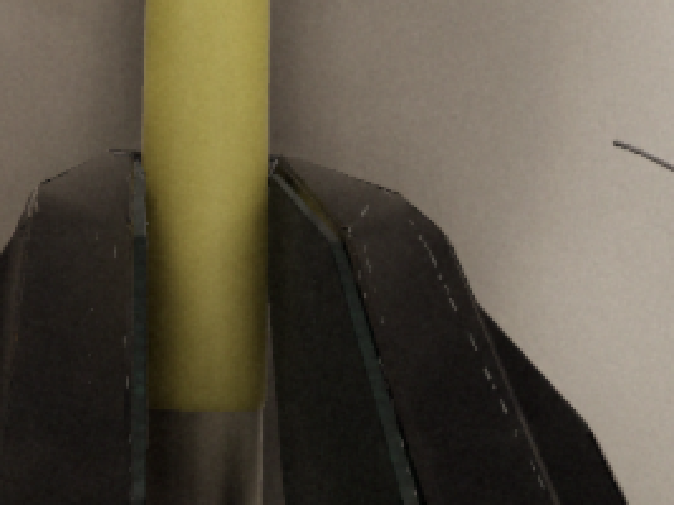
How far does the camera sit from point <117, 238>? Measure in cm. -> around 6.9 cm
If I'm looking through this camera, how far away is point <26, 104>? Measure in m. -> around 0.110 m
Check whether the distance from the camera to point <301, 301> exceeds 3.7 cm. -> yes
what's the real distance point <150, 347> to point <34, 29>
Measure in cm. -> around 4.1 cm
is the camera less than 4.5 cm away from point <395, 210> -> no
